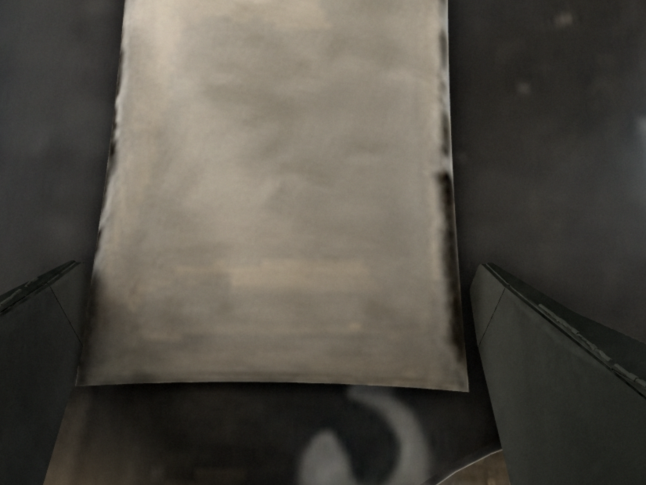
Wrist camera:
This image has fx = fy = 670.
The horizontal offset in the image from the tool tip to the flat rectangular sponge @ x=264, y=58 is 0.5 centimetres to the left.
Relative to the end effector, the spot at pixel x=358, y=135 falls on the right.
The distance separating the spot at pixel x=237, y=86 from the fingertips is 4.2 centimetres.
